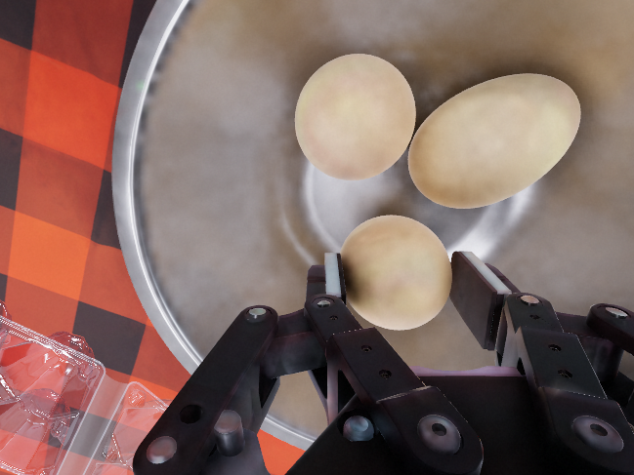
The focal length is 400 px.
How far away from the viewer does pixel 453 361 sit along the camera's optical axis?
183mm

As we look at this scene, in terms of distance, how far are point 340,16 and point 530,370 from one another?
12.5 centimetres

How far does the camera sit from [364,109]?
117mm

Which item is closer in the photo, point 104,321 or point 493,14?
point 493,14

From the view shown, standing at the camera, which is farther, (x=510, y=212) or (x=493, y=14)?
(x=510, y=212)

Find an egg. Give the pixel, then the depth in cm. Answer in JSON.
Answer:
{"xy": [400, 256], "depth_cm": 14.4}

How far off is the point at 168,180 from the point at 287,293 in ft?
0.269

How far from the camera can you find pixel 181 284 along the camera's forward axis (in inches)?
5.39

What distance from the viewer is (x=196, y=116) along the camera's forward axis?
0.128m

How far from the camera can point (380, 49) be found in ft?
0.530

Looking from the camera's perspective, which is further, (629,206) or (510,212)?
(510,212)

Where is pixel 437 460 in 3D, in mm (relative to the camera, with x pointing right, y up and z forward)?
(19, -35, 64)

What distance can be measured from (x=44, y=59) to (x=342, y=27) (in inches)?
5.24

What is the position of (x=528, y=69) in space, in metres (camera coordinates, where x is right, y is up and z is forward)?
(0.081, 0.065, 0.159)

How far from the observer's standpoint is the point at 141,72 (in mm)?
103

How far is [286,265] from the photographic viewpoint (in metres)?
0.191

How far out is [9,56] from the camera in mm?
169
